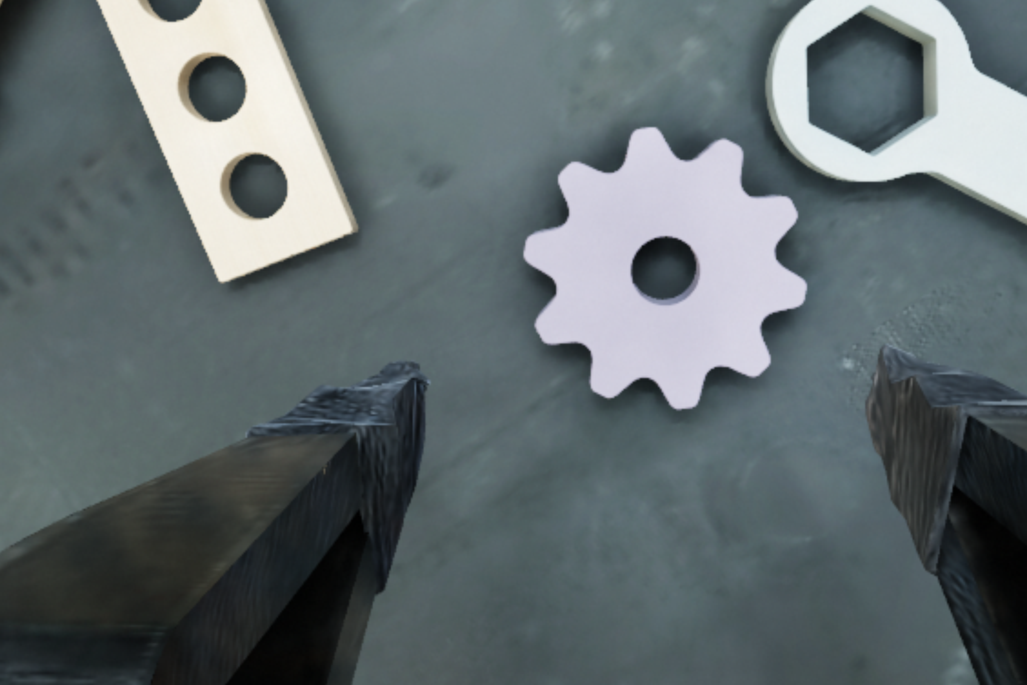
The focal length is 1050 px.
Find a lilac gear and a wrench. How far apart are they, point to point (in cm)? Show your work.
Lilac gear: at (649, 331), depth ~ 20.3 cm
Wrench: at (975, 158), depth ~ 19.9 cm
Difference in the image plane ~ 6.9 cm
Depth difference = 20.3 - 19.9 = 0.4 cm
Straight-line distance = sqrt(difference in the image plane**2 + depth difference**2) = sqrt(6.9**2 + 0.4**2) = 6.9 cm
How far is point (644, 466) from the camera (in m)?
0.217
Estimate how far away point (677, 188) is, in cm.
19.9
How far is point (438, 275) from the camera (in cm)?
21.2
